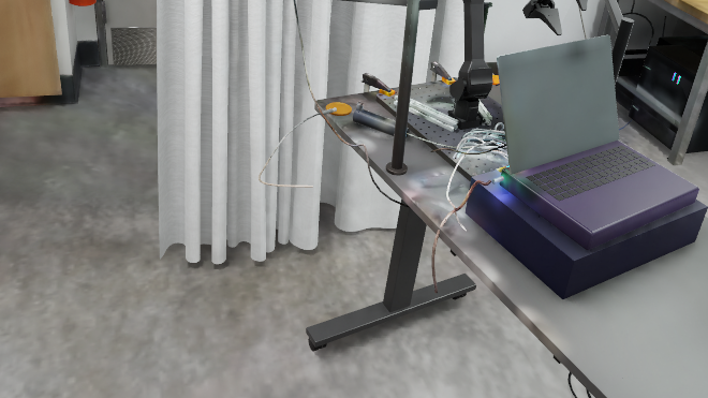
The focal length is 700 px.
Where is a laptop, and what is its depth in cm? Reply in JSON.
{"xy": [559, 119], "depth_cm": 148.3}
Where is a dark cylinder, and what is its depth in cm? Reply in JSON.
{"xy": [386, 124], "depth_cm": 175.2}
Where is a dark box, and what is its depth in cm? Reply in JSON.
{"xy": [542, 239], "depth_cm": 131.6}
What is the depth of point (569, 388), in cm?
222.8
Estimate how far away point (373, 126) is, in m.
1.77
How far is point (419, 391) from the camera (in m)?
2.14
